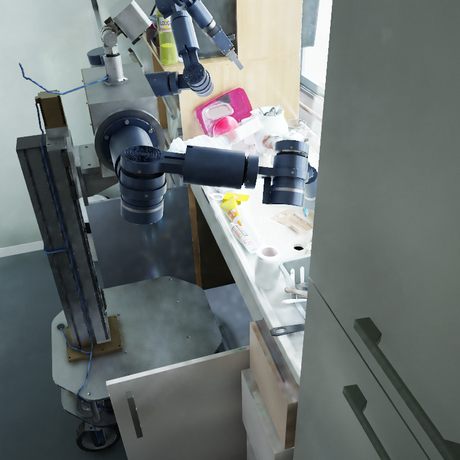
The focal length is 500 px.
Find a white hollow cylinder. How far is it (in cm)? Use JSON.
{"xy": [271, 257], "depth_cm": 129.9}
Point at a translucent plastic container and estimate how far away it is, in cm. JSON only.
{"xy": [236, 137], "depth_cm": 185.0}
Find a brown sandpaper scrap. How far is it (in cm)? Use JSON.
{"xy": [288, 221], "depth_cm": 182.6}
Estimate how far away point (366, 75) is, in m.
0.606
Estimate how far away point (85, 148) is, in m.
1.483
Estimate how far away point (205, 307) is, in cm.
195.6
